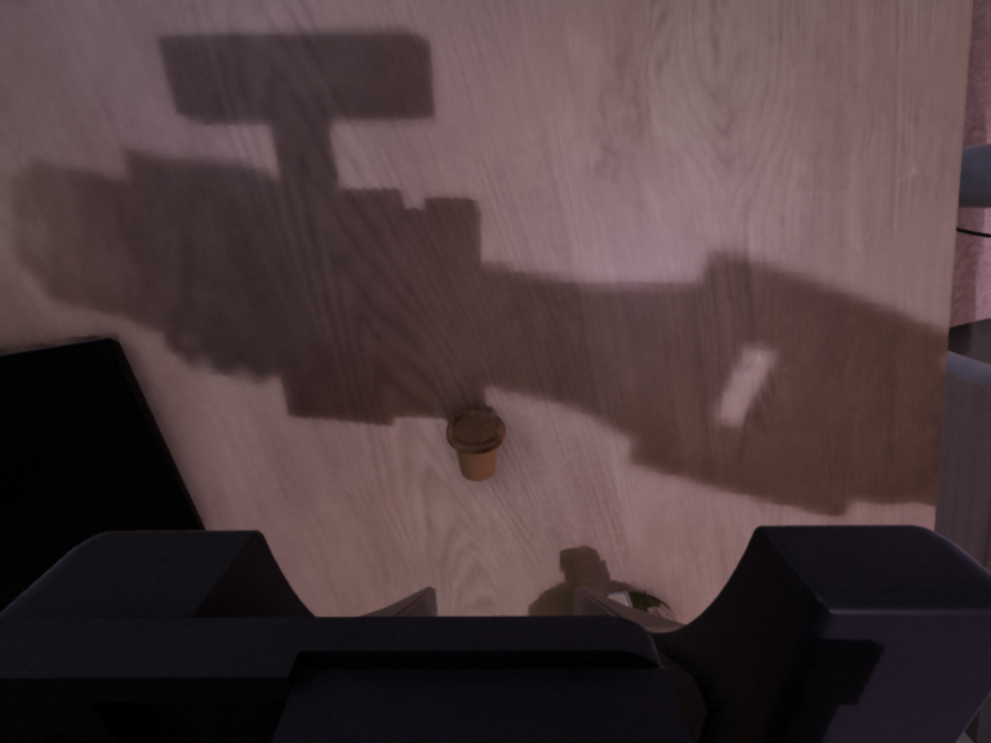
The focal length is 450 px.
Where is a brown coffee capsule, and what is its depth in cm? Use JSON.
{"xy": [478, 430], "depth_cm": 23.2}
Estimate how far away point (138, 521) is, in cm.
27.1
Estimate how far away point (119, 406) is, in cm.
24.5
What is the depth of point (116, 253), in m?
0.225
